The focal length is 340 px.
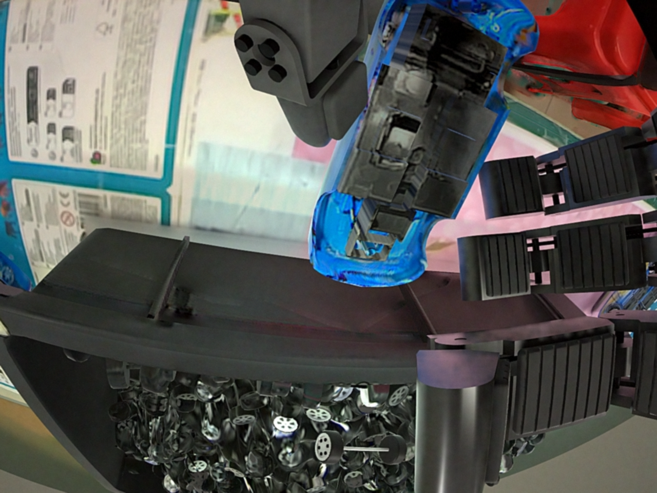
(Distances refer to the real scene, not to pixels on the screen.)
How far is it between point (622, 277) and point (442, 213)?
0.244ft

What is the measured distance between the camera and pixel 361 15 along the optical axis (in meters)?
0.076

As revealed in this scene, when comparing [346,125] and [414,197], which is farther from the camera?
[414,197]

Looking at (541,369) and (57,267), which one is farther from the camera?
(57,267)

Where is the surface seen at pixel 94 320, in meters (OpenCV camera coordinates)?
(-0.088, 0.028, 0.106)

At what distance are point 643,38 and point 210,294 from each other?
728 mm

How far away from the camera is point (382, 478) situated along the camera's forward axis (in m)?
0.236

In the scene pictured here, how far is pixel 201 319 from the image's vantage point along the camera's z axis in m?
0.143

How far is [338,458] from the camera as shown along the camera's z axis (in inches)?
6.32

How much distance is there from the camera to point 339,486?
0.216m

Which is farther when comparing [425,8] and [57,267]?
[57,267]

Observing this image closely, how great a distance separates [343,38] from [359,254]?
0.092 meters

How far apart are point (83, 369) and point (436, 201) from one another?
0.244m

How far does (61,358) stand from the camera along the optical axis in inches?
6.14

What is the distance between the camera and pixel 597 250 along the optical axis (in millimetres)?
88

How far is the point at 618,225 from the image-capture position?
82 millimetres

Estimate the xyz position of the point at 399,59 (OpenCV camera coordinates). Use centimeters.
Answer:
(2.4, -6.3, 10.2)
